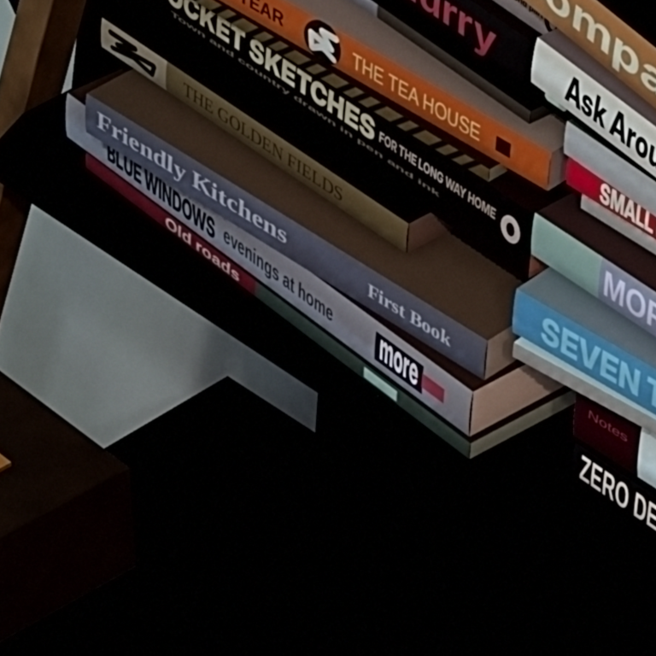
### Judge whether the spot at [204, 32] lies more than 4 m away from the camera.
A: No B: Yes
A

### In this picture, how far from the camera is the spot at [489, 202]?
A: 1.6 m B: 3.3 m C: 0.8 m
A

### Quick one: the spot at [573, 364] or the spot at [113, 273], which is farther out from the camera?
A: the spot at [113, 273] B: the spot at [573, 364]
A

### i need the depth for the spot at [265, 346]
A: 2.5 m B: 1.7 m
B

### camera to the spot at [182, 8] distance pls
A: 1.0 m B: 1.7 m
B

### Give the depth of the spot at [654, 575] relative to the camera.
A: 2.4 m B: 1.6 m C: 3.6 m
B

